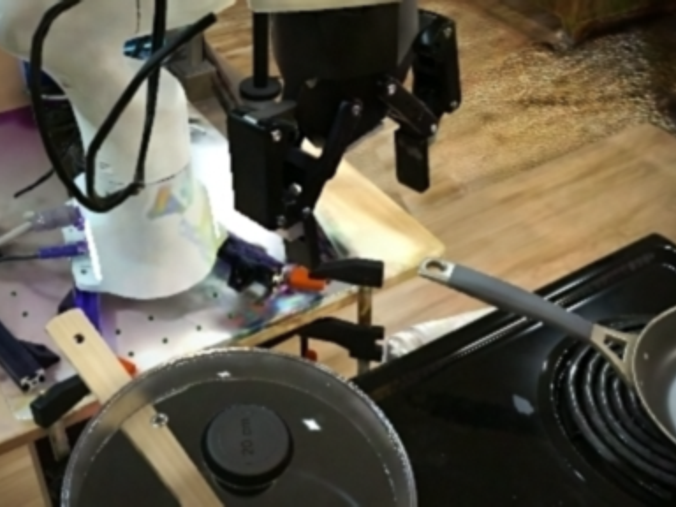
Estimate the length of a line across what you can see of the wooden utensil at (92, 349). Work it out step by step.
Physical size ~ 2.7 cm
Edges: (72, 366), (104, 341)
Size in pixels = sqrt((104 - 72)**2 + (366 - 341)**2) = 41 px
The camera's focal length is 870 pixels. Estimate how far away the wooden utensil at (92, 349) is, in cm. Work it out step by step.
Depth = focal length * physical size / size in pixels = 870 * 2.7 / 41 = 57.3 cm
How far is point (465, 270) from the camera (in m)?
0.72
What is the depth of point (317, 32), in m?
0.39
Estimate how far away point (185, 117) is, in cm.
88.6
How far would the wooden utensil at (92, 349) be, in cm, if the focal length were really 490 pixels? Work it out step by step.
Depth = focal length * physical size / size in pixels = 490 * 2.7 / 41 = 32.3 cm
